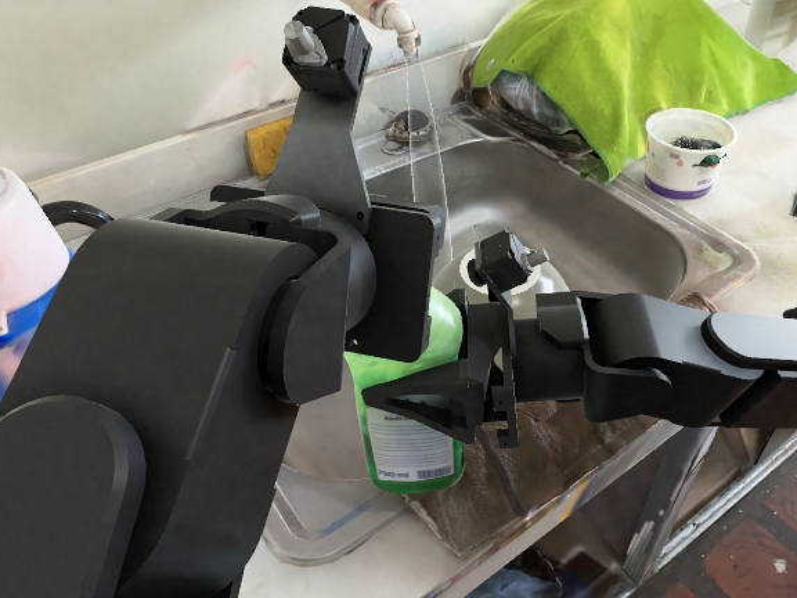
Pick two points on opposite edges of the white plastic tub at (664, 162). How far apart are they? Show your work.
Actual span: about 13.1 cm
Edge pixels: (688, 200), (692, 109)
Span in pixels = sqrt((692 - 688)^2 + (200 - 109)^2) = 91 px
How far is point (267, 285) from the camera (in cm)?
18.2
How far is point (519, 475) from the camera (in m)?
0.57
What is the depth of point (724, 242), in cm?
80.8
